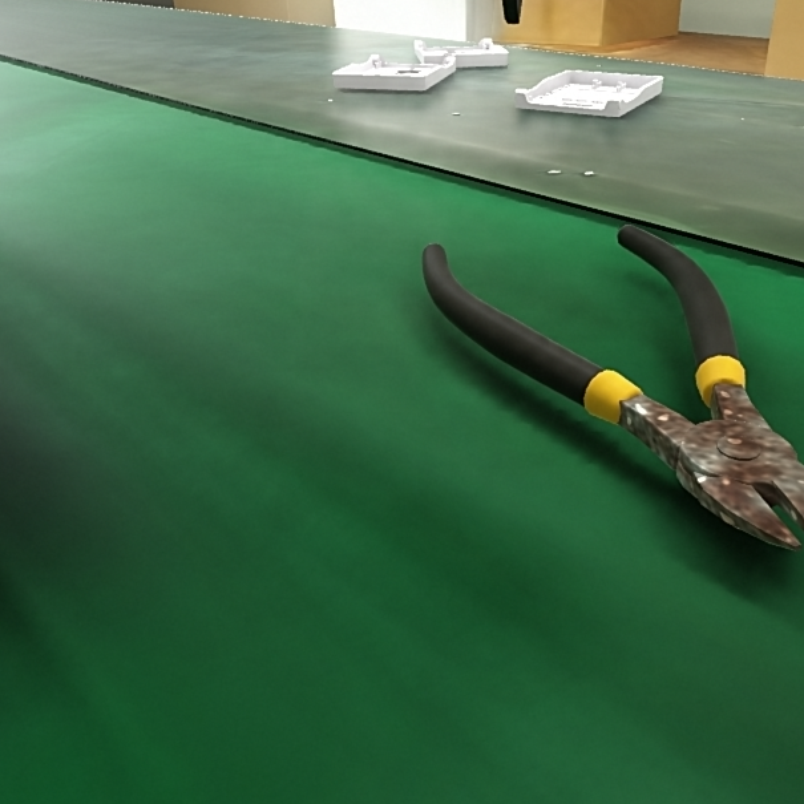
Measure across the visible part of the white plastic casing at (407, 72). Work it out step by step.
Real span: about 8.4 cm
Edges: (336, 70), (449, 74)
Apparent span = sqrt((449 - 336)^2 + (74 - 70)^2) = 113 px
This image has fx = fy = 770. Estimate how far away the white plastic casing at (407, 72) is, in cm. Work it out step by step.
Distance = focal length * real span / apparent span = 770 * 8.4 / 113 = 57.2 cm
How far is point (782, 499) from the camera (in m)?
0.14
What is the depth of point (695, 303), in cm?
20.6
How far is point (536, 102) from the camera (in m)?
0.47
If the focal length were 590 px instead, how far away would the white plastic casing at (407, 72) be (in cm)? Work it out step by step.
Distance = focal length * real span / apparent span = 590 * 8.4 / 113 = 43.9 cm
